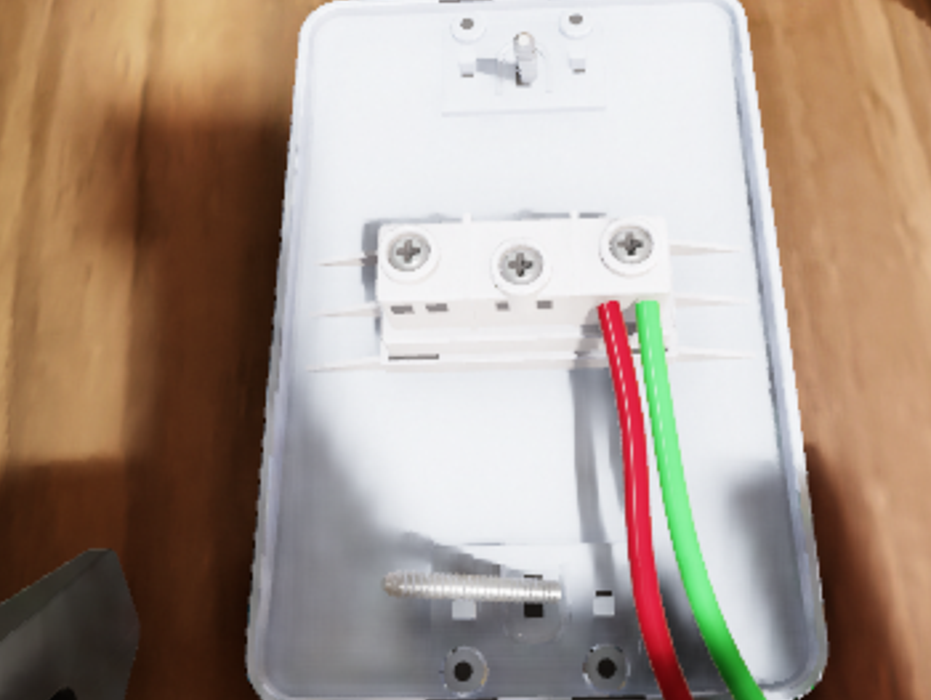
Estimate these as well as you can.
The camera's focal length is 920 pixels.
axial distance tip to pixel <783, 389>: 3.8 centimeters
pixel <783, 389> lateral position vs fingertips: 3.7 centimeters right
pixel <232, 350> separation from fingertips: 7.4 centimeters
